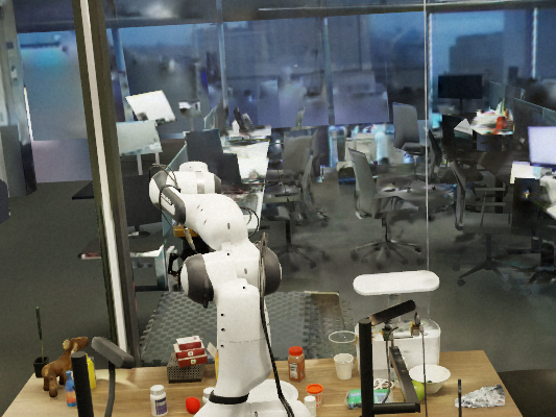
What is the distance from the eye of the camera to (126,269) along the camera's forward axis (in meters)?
2.557

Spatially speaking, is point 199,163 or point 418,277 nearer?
point 199,163

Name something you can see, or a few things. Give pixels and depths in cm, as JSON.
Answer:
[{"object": "white planter appliance", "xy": [384, 280], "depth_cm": 236.7}, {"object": "white cup", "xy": [341, 367], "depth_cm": 239.8}, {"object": "spice bottle", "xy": [293, 372], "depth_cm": 240.6}, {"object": "patterned box", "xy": [190, 373], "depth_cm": 245.2}, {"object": "brown toy", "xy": [74, 344], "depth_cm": 248.2}]

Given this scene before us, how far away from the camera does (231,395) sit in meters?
1.540

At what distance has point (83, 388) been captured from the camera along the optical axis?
1.401m

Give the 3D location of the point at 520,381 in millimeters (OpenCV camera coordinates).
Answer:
(813, 580, 2546)

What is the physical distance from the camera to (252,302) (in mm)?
1551

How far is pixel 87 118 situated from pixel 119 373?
0.851 metres

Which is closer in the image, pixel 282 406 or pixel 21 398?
pixel 282 406

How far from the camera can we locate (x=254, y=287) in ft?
5.192

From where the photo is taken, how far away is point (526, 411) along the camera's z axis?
2347mm

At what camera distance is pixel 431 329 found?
238.6 cm

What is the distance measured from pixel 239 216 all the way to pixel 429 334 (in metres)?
0.950

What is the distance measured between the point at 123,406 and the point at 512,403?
1.159 metres

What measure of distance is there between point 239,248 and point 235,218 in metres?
0.066

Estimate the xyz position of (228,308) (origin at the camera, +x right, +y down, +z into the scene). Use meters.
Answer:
(-0.099, 0.202, 1.549)

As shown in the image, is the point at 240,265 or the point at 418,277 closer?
the point at 240,265

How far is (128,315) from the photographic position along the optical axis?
2.573 m
